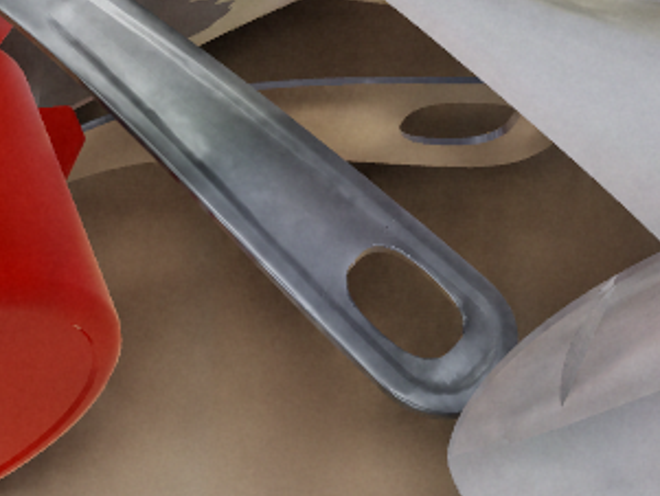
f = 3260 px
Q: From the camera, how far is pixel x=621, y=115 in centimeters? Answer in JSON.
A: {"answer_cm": 36.8}
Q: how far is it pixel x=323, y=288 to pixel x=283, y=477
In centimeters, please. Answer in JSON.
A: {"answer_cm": 3.0}
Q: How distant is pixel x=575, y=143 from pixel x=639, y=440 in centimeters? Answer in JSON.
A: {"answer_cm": 4.7}
